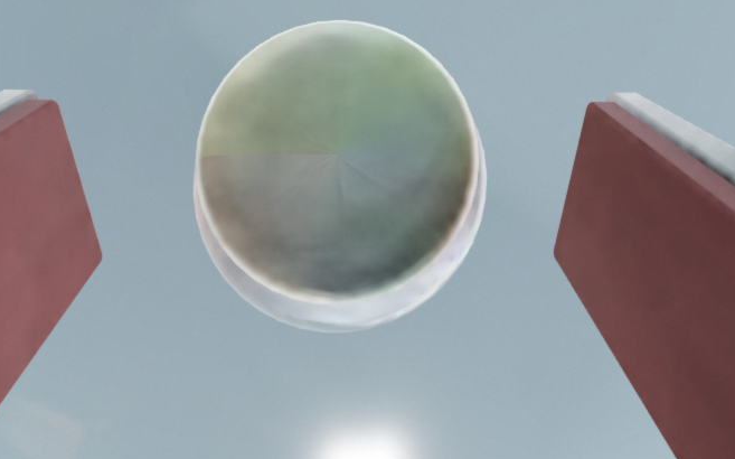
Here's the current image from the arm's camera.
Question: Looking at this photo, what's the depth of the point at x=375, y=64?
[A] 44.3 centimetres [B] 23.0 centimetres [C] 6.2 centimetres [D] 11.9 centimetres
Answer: [C]

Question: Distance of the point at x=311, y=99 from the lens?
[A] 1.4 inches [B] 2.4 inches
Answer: [B]

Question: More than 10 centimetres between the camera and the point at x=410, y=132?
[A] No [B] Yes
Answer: [A]

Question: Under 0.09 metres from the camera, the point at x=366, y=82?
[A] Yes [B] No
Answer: [A]

